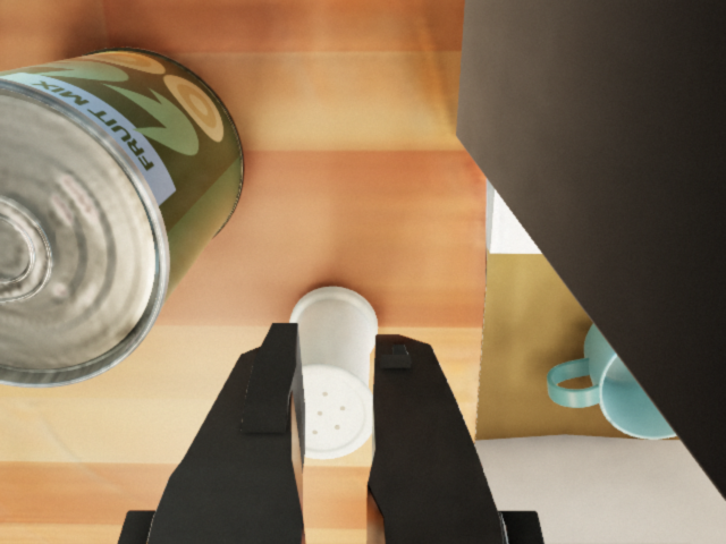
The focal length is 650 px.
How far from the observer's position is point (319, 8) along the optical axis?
180 millimetres

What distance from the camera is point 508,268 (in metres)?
0.314

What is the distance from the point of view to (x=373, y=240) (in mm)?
206

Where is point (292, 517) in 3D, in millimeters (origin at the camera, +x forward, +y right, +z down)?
(85, -9, 32)

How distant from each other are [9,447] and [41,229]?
155 mm

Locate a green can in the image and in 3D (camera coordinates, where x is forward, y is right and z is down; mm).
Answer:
(191,192), at (147, -39, -18)

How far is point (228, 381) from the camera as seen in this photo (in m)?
0.104

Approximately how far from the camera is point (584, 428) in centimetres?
35.3

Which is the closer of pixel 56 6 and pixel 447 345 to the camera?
pixel 56 6

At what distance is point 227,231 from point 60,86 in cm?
8.5

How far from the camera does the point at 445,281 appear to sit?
211 mm

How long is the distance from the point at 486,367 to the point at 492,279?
0.050 metres

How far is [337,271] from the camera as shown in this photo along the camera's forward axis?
0.211 meters

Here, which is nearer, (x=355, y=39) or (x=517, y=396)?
(x=355, y=39)

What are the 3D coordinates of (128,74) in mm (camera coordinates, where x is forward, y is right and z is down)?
(155, -56, -47)

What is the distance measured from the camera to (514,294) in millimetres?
319

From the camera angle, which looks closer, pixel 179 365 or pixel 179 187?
pixel 179 187

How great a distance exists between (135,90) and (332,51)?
0.199ft
